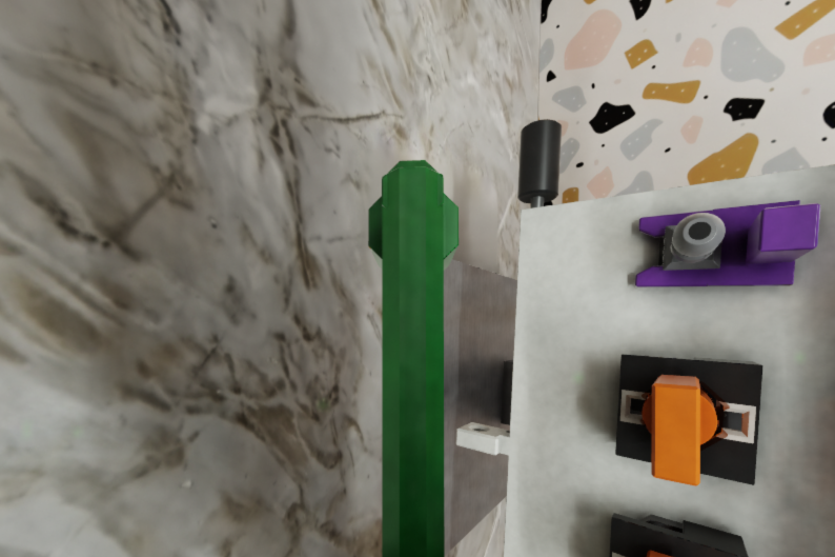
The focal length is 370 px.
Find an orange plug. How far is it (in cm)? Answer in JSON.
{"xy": [668, 404], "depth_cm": 11.6}
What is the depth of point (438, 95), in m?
0.28
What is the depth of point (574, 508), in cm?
18.1
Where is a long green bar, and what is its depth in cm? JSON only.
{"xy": [418, 231], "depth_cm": 8.1}
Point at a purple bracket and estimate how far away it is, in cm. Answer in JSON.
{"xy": [754, 233], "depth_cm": 12.7}
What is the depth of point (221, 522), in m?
0.16
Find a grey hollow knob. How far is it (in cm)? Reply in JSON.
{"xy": [689, 252], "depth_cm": 12.9}
